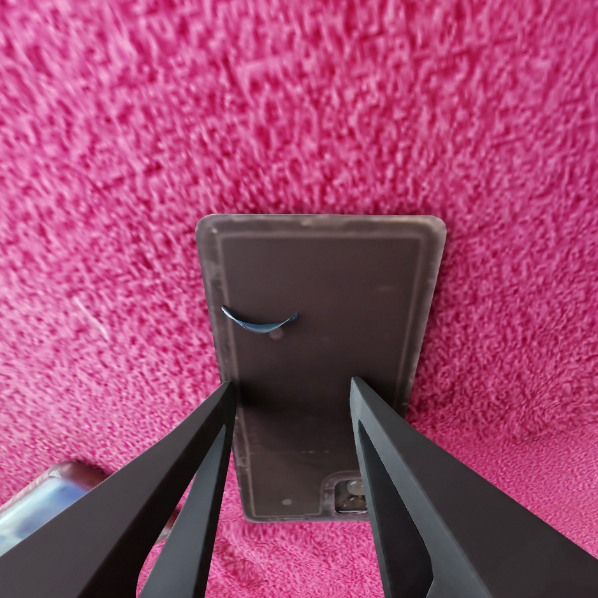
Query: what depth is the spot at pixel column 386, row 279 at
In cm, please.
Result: around 8.8 centimeters
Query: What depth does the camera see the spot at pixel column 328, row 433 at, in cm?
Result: around 12.0 centimeters
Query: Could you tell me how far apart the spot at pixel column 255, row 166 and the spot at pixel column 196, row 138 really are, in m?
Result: around 0.018 meters
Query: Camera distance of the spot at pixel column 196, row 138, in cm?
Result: around 8.0 centimeters
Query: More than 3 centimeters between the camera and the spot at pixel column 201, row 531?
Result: yes
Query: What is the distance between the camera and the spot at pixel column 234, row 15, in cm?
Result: around 6.8 centimeters
